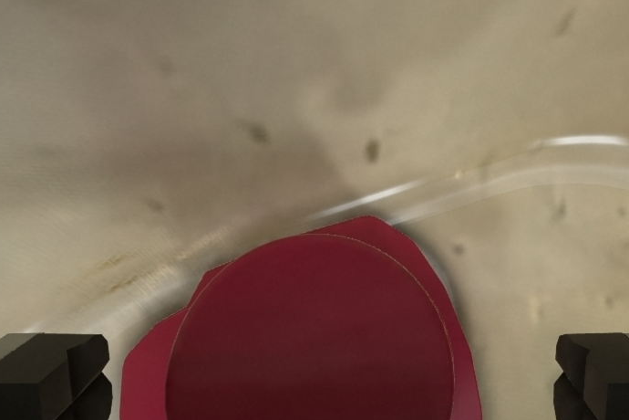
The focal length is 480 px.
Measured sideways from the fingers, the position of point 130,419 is 2.8 inches to the left.
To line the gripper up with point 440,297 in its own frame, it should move 1.3 inches to the right and 1.0 inches down.
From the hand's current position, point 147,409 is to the left.
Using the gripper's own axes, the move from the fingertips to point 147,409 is 2.6 inches to the left, 2.2 inches down and 2.7 inches forward.
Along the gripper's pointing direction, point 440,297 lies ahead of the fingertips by 3.5 inches.
